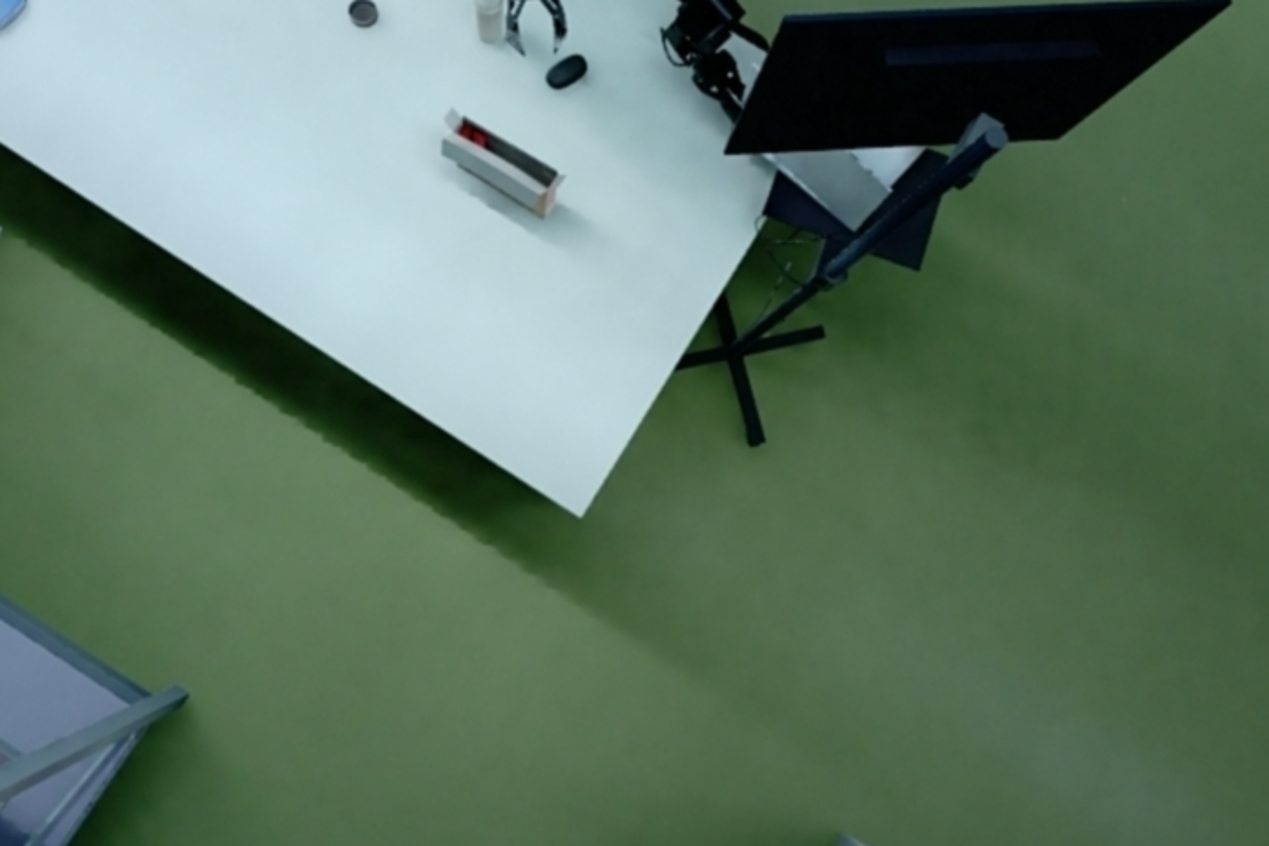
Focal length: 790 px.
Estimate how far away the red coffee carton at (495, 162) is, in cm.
168.3
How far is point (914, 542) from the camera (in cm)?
247.9
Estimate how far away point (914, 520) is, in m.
2.493
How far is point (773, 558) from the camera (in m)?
2.447
